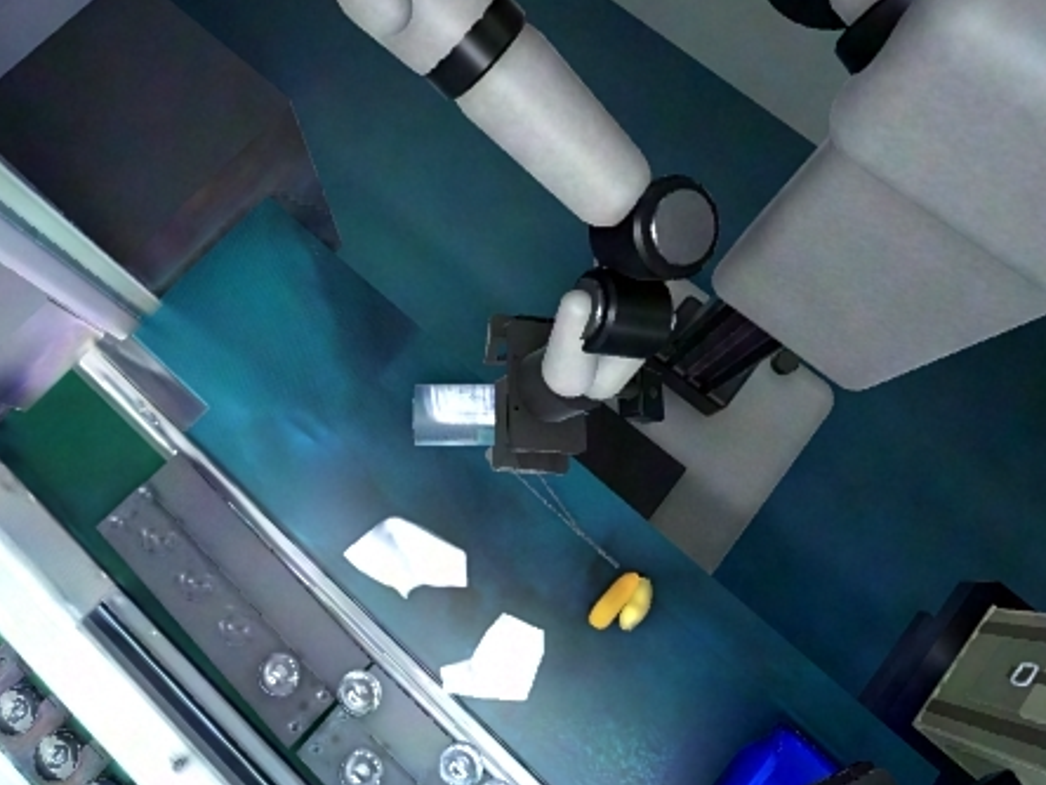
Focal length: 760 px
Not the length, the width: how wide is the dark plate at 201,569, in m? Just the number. 0.102
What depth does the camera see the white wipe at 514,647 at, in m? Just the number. 0.695
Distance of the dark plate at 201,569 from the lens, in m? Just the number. 0.702
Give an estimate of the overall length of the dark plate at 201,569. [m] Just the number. 0.266
